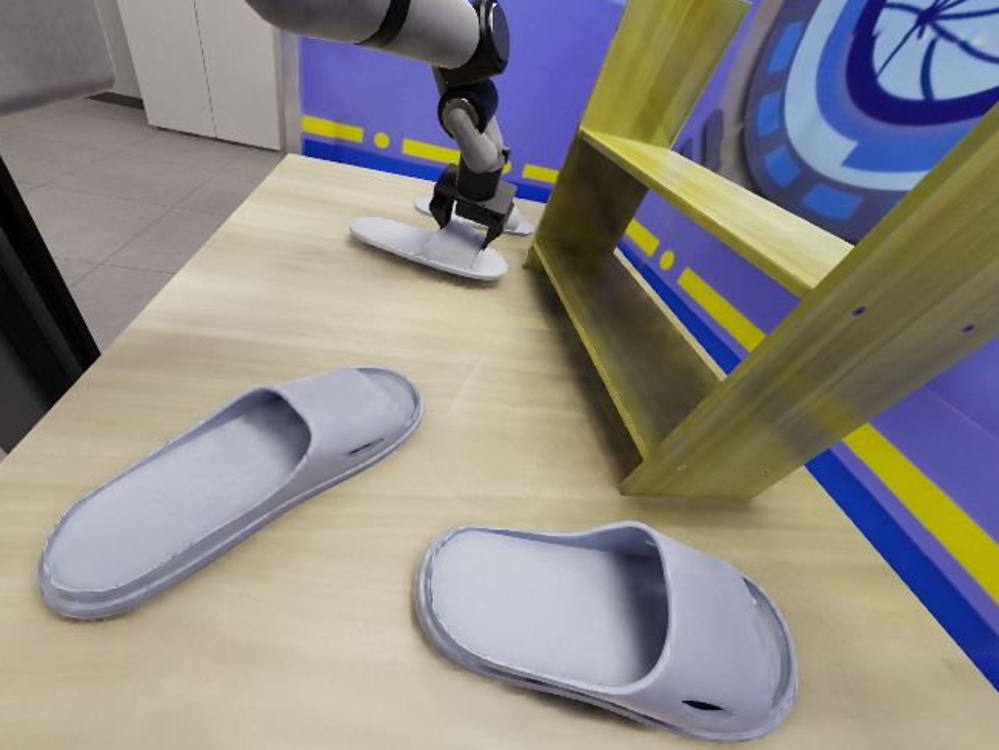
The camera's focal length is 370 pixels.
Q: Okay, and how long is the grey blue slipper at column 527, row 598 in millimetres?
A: 269 mm
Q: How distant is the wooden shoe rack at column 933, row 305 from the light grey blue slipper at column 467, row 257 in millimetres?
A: 428 mm
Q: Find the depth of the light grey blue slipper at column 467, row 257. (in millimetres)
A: 550 mm
